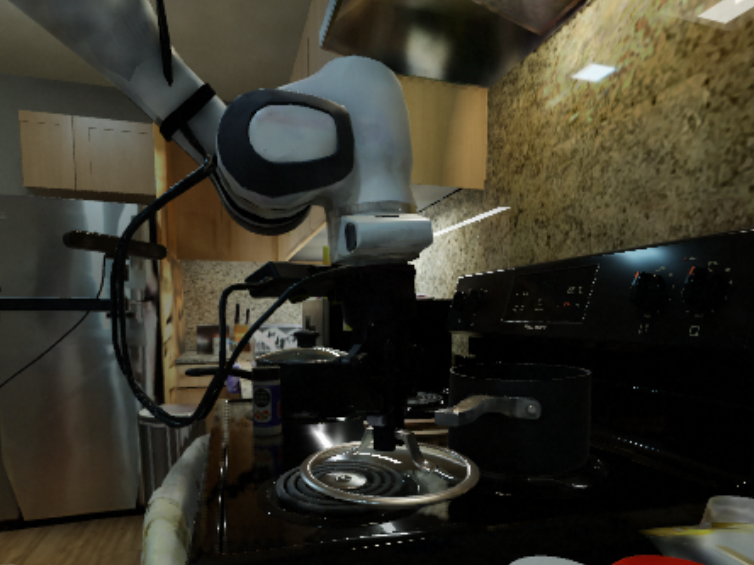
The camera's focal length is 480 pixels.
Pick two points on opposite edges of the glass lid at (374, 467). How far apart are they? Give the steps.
Physical size ≈ 17.2 cm
Edges: (302, 463), (478, 474)
Size in the image = √((478 − 302)² + (474 − 463)²) = 176 px
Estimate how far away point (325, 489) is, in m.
0.419
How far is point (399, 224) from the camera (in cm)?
38.0
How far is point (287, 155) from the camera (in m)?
0.386
